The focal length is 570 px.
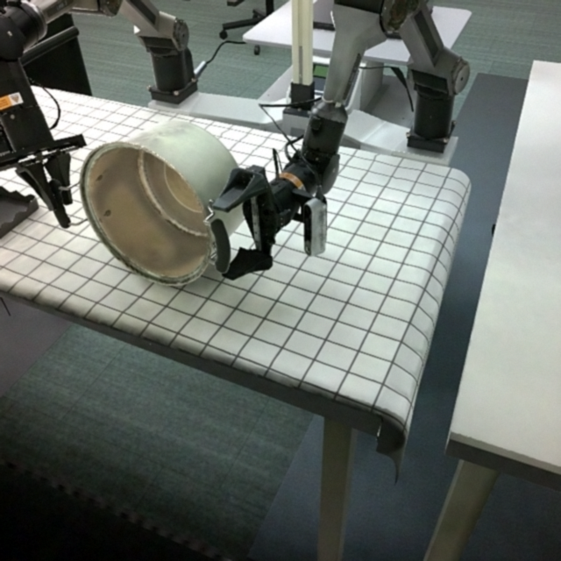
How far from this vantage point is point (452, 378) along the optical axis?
1.643 metres

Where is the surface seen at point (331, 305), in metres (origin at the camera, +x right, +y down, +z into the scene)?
(0.074, 0.036, 0.821)

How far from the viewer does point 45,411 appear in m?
1.596

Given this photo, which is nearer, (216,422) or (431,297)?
(431,297)

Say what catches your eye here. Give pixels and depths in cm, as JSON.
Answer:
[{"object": "silver pot", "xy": [166, 194], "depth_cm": 93.2}]

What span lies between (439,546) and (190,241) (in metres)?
0.680

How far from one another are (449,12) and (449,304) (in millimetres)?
877

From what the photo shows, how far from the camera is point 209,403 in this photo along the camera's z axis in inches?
63.10

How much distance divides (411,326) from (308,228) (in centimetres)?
19.8

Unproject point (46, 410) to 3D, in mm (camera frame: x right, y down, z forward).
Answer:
(-661, 367, 1598)

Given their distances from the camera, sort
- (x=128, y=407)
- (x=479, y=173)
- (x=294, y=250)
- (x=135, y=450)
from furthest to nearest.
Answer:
1. (x=479, y=173)
2. (x=128, y=407)
3. (x=135, y=450)
4. (x=294, y=250)

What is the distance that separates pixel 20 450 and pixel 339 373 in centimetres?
114.1

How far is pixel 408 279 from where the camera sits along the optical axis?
0.857m

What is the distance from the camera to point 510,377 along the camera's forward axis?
72.1 centimetres

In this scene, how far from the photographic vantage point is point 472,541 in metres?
1.301

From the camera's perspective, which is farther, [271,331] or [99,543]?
[99,543]

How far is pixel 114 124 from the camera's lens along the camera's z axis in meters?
1.255

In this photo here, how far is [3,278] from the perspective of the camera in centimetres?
87.9
